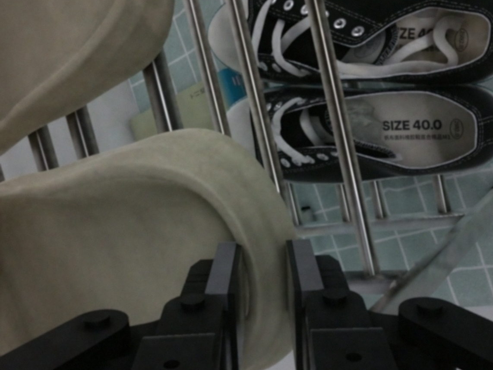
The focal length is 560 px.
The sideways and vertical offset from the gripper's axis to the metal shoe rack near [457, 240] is 14.0 centimetres right and 7.4 centimetres down.
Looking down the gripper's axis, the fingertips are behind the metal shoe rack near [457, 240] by 23.7 centimetres.
